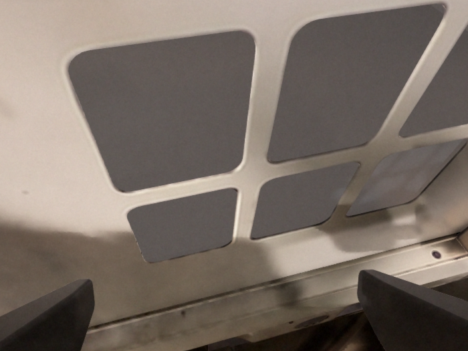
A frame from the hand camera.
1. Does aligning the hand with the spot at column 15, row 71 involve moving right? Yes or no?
no
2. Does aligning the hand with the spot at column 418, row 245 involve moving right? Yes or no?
yes
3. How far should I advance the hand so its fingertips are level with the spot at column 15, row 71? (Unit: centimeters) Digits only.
3.4
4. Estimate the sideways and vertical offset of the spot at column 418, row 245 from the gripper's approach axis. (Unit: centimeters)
28.0 to the right, 11.1 down
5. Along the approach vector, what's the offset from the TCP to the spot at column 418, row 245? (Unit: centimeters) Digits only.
29.6
